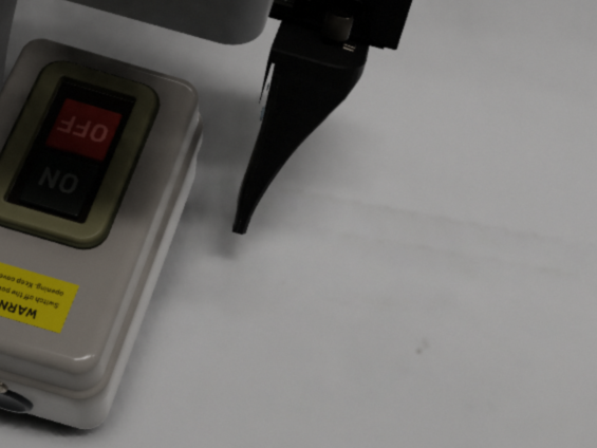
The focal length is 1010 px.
> Which one is more distant from the lens: the surface at column 225, row 90 or the grey switch box at column 22, row 320? Reply in plain English.
In terms of distance to the camera, between the surface at column 225, row 90 and the grey switch box at column 22, row 320 the larger belongs to the surface at column 225, row 90.
> how about the surface at column 404, row 234, is it farther than 20 cm from the camera
Yes or no?
yes
> Estimate the camera's range to the surface at column 433, row 308. Reply in plain English.
In this image, the depth of the surface at column 433, row 308 is roughly 32.5 cm.
> what depth is the surface at column 553, row 358 at
Reply in plain English.
The surface at column 553, row 358 is at a depth of 32.2 cm.
> Depth to the surface at column 534, row 245, please. Reply in plain English.
The surface at column 534, row 245 is at a depth of 34.2 cm.
> Compute the depth of the surface at column 179, row 210 in camera coordinates. Reply in plain English.
The distance between the lens and the surface at column 179, row 210 is 31.2 cm.
